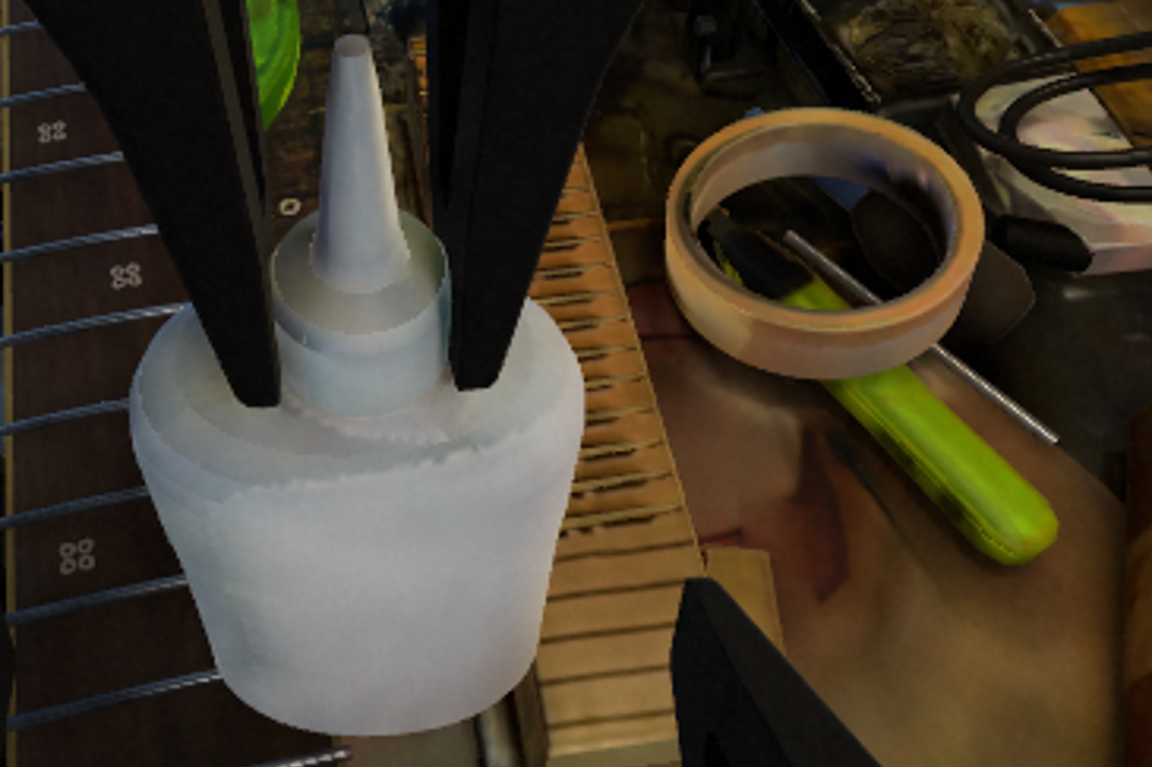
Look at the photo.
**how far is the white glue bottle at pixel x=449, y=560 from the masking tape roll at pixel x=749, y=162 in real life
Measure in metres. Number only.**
0.309

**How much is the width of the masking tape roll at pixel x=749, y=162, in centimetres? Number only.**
9.1

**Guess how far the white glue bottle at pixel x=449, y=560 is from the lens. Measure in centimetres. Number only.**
11.6

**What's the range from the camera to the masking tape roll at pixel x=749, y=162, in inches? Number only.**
15.6

